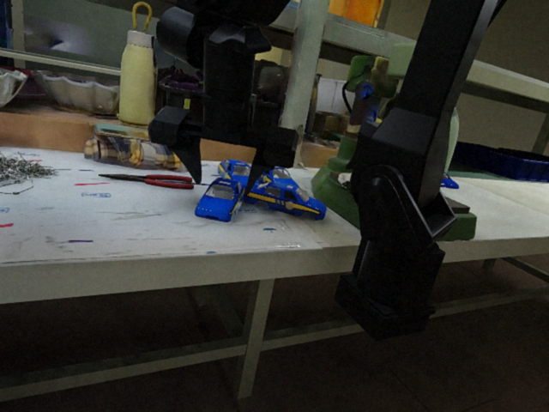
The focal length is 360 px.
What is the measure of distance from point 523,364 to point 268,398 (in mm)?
1128

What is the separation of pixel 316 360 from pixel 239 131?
109.1 centimetres

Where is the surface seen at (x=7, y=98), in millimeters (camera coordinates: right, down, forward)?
(-457, -184, 610)

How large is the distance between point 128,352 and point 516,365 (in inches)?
59.92

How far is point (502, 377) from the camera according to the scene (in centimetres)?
138.7

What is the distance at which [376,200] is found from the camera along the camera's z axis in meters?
0.270

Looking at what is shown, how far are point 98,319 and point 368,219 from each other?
4.243 ft

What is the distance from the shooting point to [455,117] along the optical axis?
46.12 inches

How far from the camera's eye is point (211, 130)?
431mm

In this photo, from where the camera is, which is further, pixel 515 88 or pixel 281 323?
pixel 281 323

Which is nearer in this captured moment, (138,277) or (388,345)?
(138,277)

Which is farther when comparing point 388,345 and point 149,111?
point 388,345

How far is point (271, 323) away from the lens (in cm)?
144.5

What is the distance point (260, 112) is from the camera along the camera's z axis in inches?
32.66

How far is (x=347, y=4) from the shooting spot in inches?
34.93

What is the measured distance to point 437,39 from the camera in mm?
254

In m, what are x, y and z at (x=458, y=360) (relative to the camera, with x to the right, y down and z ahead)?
(0.739, 0.622, 1.433)
